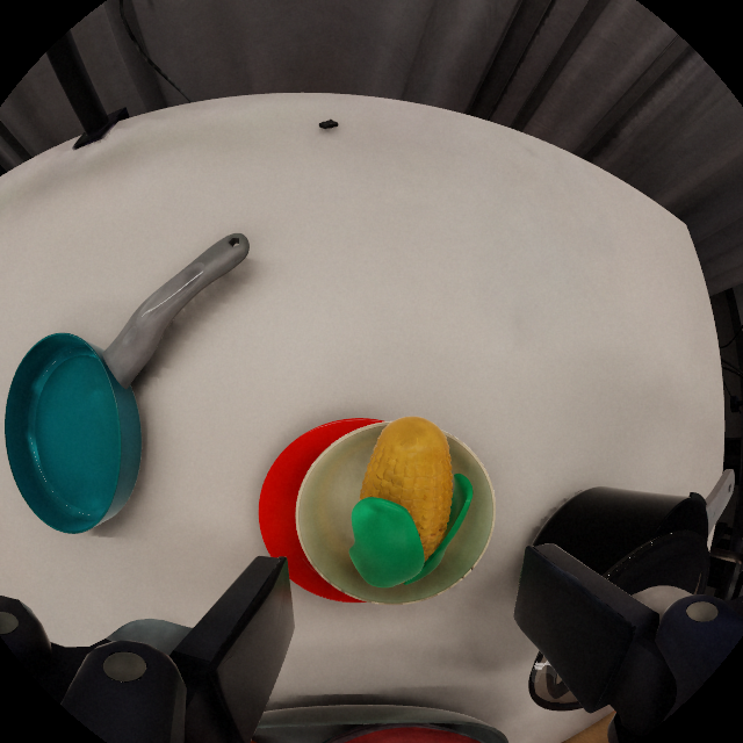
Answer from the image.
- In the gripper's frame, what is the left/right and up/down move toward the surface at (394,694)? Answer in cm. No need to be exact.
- You'd move 1cm to the right and 16cm down.
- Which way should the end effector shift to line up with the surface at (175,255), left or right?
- Left, as far as I can tell.
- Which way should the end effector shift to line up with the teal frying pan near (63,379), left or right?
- Left, as far as I can tell.
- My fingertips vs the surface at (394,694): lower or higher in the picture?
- The fingertips are higher in the picture.
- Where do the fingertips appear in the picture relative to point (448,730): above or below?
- In the picture, the fingertips are above point (448,730).
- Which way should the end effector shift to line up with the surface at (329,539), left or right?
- Left, as far as I can tell.
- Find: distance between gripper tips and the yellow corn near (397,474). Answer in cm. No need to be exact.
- approx 4cm
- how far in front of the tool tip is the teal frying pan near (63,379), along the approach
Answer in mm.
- It's 65mm.
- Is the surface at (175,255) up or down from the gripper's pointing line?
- You'd move up.
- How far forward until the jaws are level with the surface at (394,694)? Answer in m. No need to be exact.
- Still 0.09m.
